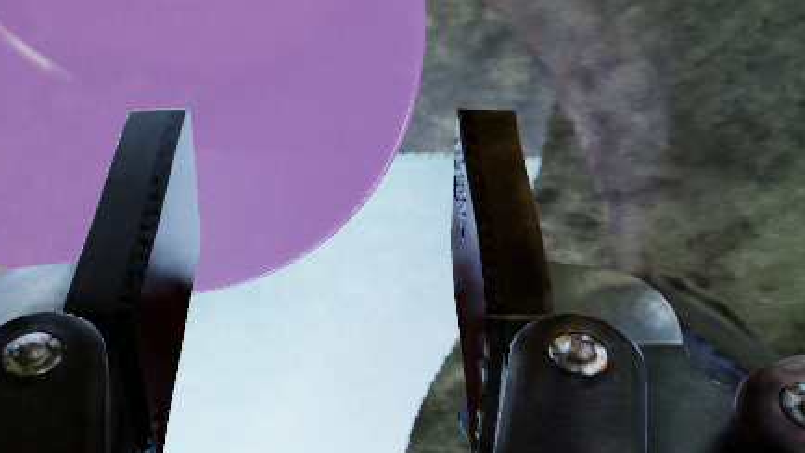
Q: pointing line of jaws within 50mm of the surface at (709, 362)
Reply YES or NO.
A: NO
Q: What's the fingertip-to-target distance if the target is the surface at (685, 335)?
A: 124mm
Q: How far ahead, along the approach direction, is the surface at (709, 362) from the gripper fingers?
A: 56mm
